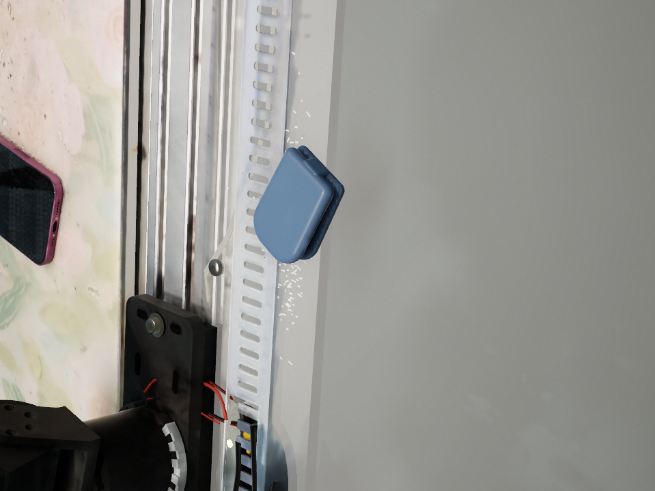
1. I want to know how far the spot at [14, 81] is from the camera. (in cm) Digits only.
101.0
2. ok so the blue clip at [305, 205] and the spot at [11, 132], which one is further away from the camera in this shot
spot at [11, 132]
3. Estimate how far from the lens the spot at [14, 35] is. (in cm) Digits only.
100.0
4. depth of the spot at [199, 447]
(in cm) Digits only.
88.9
